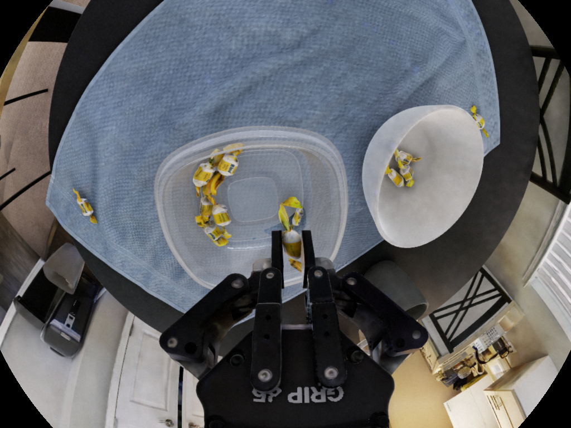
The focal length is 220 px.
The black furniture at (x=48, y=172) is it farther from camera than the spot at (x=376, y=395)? Yes
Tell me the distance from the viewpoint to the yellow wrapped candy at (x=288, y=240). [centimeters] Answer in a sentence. In camera coordinates, the yellow wrapped candy at (x=288, y=240) has a depth of 15.0 cm.
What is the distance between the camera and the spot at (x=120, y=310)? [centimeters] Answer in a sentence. From the lens, the spot at (x=120, y=310) is about 118.0 cm away.
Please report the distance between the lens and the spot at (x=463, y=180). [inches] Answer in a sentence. The distance from the camera to the spot at (x=463, y=180) is 8.1 in.
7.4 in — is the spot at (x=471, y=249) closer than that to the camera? No
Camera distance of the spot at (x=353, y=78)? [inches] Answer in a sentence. Looking through the camera, the spot at (x=353, y=78) is about 7.1 in away.
